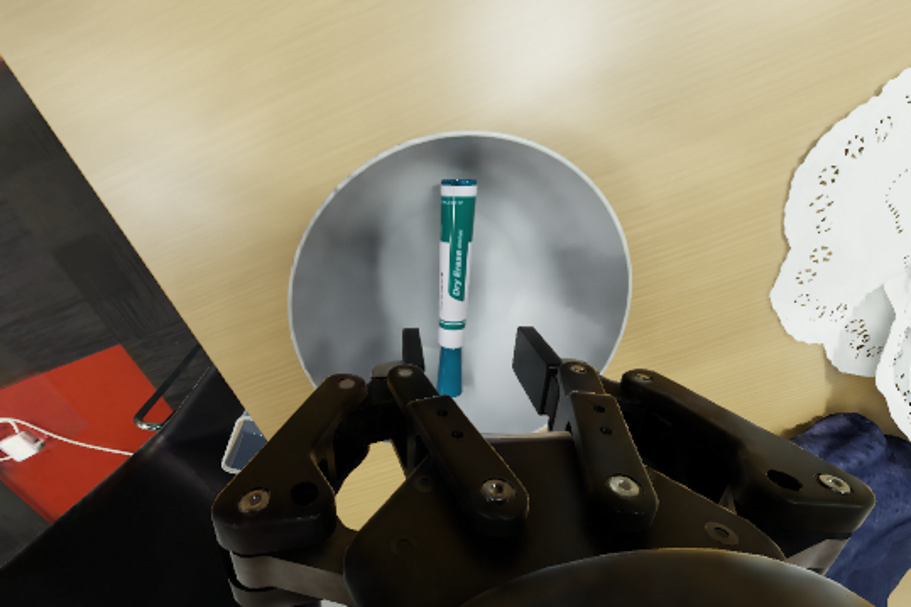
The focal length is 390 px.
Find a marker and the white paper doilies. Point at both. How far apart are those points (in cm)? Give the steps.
Marker: at (452, 337), depth ≈ 23.4 cm
White paper doilies: at (859, 212), depth ≈ 24.2 cm
Gap across the image ≈ 26.6 cm
Depth gap = 24.2 - 23.4 = 0.8 cm
Distance = √(gap across the image² + depth gap²) = √(26.6² + 0.8²) = 26.6 cm
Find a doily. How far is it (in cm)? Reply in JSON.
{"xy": [898, 410], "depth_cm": 27.2}
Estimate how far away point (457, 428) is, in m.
0.092
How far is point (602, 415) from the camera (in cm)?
9.8
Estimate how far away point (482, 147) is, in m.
0.181
